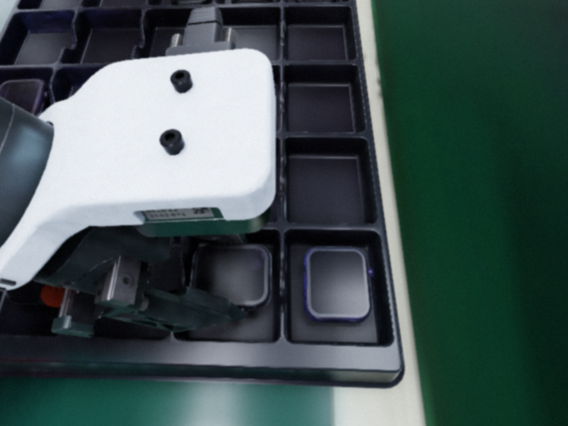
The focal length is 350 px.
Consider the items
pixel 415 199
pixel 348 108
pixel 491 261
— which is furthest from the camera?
pixel 348 108

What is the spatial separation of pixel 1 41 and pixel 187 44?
30.0cm

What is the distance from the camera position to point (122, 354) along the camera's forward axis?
0.577 ft

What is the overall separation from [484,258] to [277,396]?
0.523 feet

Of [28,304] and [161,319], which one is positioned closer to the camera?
[161,319]

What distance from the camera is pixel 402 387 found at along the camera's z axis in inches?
7.51

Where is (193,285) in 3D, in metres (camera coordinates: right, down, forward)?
(-0.052, 0.042, 0.193)

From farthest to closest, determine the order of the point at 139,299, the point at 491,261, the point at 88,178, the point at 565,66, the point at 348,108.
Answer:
the point at 565,66 → the point at 348,108 → the point at 491,261 → the point at 139,299 → the point at 88,178

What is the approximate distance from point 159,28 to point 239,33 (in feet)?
0.244

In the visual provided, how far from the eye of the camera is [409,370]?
19.5 centimetres

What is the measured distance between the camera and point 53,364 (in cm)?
17.8

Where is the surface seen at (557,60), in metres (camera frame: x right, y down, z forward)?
(0.229, -0.126, 0.325)

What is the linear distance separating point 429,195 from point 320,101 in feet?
0.368

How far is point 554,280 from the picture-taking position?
227 mm

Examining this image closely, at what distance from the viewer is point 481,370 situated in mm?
199

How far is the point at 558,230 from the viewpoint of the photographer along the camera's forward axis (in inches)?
9.61

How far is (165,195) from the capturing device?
79 millimetres

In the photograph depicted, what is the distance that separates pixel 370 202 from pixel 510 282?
10.0 cm

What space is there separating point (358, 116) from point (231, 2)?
0.576ft

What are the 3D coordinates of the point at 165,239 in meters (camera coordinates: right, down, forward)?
(-0.043, 0.010, 0.123)

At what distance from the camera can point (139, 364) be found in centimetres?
17.5

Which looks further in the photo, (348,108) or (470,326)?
(348,108)

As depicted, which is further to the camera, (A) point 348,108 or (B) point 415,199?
(A) point 348,108
